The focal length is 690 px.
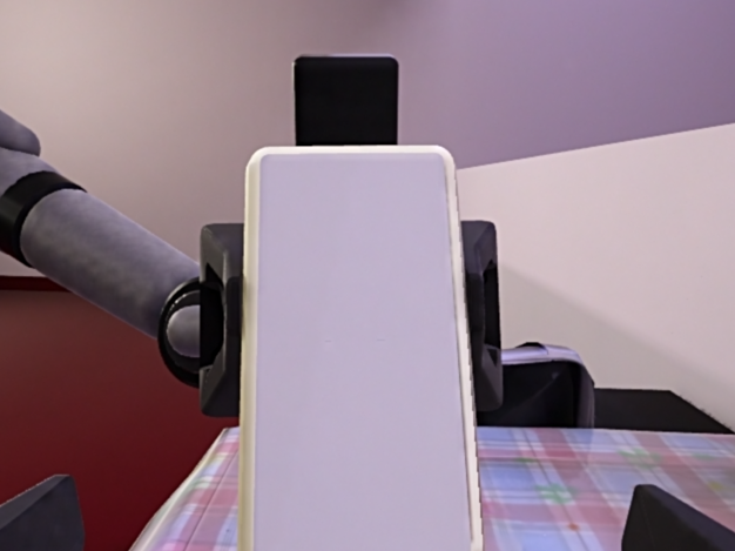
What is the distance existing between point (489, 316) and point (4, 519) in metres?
0.18

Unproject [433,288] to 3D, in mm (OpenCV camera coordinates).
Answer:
(17, 3, 174)

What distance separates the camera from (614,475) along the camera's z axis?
24.38 inches

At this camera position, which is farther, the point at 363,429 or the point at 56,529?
the point at 363,429

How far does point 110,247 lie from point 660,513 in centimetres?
37.6

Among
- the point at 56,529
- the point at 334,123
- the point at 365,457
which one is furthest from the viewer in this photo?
the point at 334,123

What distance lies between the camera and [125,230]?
427mm

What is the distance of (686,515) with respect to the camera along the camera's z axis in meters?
0.10

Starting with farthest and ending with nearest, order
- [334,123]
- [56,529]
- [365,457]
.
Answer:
[334,123]
[365,457]
[56,529]

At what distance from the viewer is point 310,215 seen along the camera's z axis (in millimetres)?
179

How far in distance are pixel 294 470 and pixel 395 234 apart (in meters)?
0.06

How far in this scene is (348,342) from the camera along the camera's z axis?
16.9 centimetres

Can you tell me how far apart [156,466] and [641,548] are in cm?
172.4

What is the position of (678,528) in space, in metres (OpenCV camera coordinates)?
(0.043, 0.035, 0.095)

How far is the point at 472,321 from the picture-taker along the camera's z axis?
176mm

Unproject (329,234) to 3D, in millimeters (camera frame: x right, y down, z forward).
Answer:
(-10, -10, 178)

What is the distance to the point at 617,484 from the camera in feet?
1.97

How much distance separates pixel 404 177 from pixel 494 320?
0.08 m

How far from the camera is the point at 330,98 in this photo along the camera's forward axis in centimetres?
27.2

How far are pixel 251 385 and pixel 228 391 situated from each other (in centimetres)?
5.1

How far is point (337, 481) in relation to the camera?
15.9 centimetres

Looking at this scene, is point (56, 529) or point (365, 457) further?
point (365, 457)

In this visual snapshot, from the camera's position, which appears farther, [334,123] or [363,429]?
[334,123]
